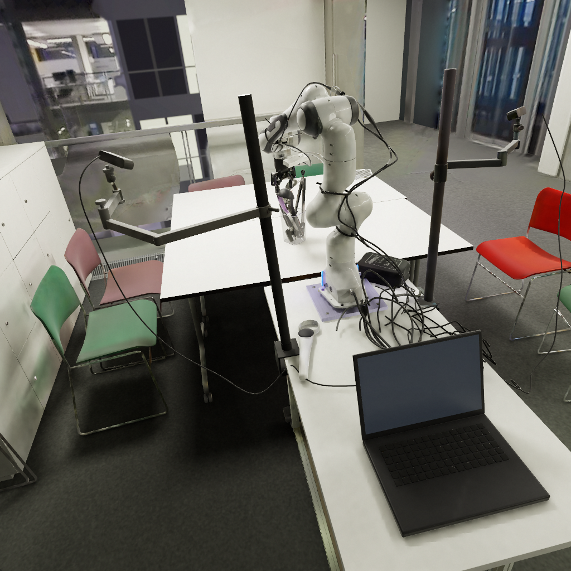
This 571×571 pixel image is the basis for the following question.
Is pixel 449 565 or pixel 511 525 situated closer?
pixel 449 565

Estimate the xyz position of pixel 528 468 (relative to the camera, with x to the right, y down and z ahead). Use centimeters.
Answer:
(57.1, 43.0, 96.7)

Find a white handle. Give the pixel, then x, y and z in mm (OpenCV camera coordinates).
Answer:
(308, 337), at (80, 180, 1422)

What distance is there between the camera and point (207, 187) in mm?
3232

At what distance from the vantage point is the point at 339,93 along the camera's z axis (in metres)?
1.448

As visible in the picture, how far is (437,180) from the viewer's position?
53.09 inches

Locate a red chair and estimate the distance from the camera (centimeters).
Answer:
(520, 248), 255.3 centimeters

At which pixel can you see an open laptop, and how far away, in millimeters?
[455, 440], 1028 millimeters

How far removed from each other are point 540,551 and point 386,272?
104.2cm

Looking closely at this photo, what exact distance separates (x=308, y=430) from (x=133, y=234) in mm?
704

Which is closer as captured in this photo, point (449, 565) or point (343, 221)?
point (449, 565)

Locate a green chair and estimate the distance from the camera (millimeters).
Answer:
[121, 320], 2197 millimeters

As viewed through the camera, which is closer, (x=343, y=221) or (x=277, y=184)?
(x=343, y=221)

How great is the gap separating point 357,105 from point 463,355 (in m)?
0.878

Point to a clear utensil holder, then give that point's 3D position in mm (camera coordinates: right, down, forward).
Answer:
(289, 226), at (19, -306, 2122)

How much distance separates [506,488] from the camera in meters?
0.913

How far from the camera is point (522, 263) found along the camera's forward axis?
2.392 metres

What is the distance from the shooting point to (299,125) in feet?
4.526

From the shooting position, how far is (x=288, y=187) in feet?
6.789

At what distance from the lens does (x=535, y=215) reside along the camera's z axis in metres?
2.616

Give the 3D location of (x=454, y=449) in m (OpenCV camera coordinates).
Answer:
(0.413, 0.400, 1.007)

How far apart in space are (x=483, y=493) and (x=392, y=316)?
2.198ft
